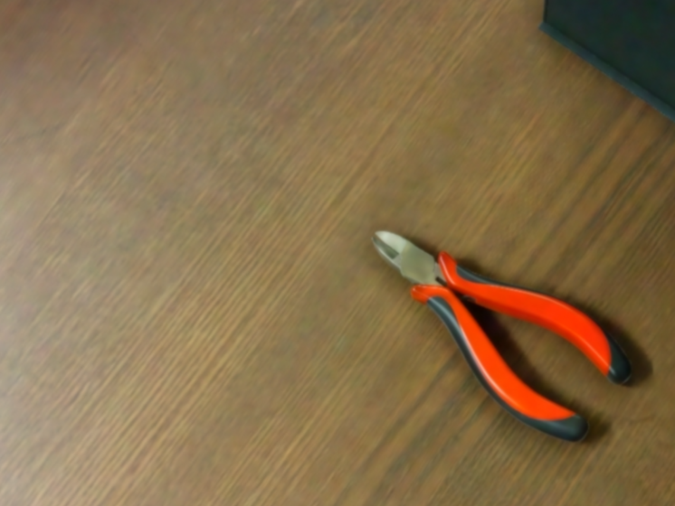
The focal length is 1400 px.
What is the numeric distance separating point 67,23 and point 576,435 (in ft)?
0.89

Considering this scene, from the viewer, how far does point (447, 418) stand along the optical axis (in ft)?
1.74

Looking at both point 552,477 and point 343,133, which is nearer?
point 552,477

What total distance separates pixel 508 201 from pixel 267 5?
131mm

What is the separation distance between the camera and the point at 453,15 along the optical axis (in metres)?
0.58

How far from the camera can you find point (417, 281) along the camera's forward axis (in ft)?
1.76

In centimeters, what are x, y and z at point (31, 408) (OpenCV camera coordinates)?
(-11.8, 6.0, 54.7)

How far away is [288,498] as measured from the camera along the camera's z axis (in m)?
0.53

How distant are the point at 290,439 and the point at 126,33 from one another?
18.4cm

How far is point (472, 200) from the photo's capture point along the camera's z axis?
0.55m

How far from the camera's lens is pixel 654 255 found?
540 mm

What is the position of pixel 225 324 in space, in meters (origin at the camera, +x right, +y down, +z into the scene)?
(-0.043, 0.028, 0.549)

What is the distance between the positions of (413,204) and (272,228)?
57mm

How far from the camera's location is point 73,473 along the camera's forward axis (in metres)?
0.54

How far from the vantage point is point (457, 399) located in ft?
1.74

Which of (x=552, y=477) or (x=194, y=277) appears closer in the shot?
(x=552, y=477)

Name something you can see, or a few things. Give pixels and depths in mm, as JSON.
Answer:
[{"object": "red handled cutting pliers", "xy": [495, 370], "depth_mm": 519}]
